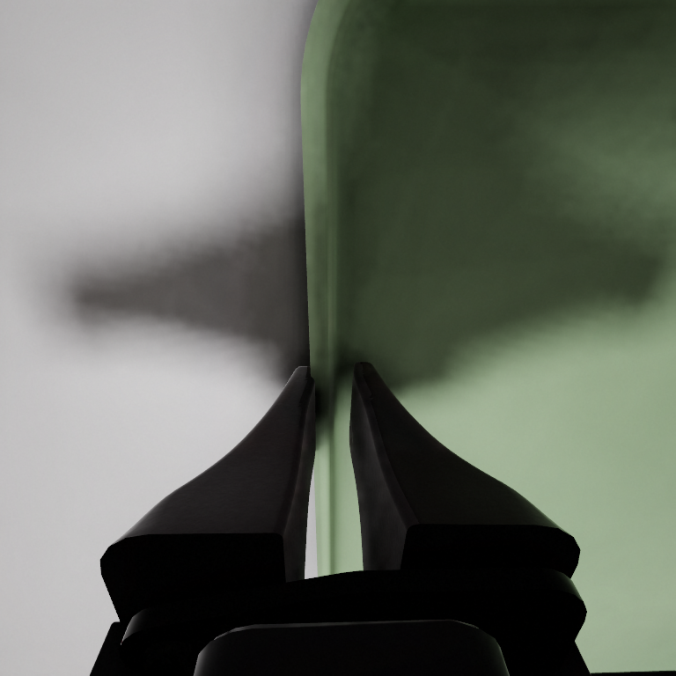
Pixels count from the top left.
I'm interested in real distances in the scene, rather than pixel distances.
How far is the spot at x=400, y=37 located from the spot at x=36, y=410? 138 mm
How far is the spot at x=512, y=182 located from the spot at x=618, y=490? 129 mm
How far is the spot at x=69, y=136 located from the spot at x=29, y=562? 155 mm
